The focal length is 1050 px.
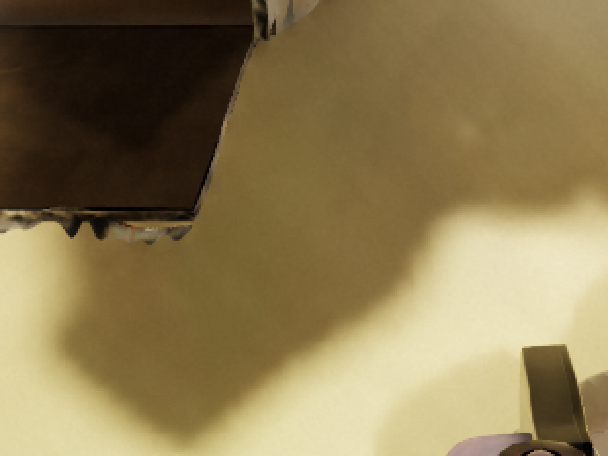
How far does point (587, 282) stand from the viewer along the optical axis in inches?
15.89

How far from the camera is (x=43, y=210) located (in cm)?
19.1

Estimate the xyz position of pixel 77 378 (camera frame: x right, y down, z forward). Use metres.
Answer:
(-0.092, 0.062, 0.442)

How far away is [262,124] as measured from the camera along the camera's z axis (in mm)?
401

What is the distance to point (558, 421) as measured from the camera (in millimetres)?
137

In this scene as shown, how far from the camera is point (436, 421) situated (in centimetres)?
42.9

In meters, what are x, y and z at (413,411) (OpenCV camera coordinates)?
(0.045, 0.075, 0.429)

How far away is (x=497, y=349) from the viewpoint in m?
0.416

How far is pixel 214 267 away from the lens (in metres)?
0.421

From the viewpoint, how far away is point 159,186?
193 millimetres

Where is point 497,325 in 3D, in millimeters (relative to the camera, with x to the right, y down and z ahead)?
(77, 39, 413)

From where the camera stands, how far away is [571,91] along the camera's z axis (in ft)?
1.257
